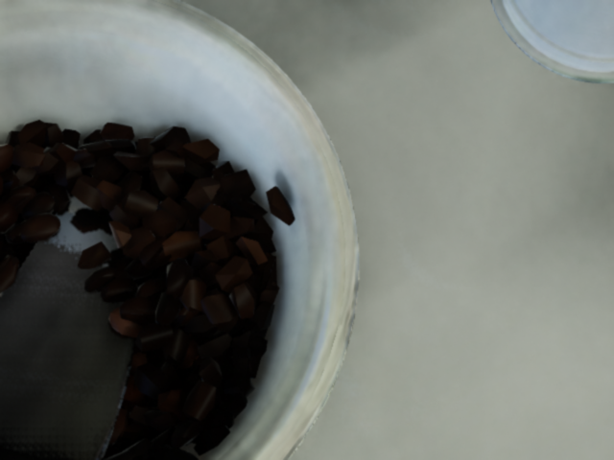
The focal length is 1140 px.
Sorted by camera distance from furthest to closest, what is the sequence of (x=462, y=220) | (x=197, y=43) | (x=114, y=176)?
(x=462, y=220)
(x=114, y=176)
(x=197, y=43)

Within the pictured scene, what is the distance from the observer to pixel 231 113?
312mm

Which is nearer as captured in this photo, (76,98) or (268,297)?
(268,297)

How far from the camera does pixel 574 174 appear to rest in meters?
0.358

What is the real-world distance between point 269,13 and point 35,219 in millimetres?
104

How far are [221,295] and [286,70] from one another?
0.091 meters

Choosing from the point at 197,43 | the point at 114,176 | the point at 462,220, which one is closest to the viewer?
the point at 197,43

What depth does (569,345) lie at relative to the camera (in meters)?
0.342

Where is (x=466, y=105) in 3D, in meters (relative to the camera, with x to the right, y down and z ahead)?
(0.051, -0.040, 0.363)

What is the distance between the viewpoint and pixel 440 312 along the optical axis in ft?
1.128

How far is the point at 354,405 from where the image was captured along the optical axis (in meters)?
0.335

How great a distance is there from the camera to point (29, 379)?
30.1cm

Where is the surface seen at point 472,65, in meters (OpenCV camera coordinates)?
(0.053, -0.053, 0.367)

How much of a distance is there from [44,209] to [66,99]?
0.033 metres

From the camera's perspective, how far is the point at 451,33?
37.0 centimetres

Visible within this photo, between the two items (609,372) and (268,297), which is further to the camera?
(609,372)

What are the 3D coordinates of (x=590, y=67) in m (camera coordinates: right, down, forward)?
(0.064, -0.037, 0.259)

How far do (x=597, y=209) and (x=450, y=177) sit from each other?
47mm

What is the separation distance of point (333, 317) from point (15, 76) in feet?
0.385

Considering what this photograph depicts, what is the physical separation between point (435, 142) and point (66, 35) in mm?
119

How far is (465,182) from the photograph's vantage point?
0.356 meters

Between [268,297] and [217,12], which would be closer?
[268,297]

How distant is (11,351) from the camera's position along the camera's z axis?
305mm
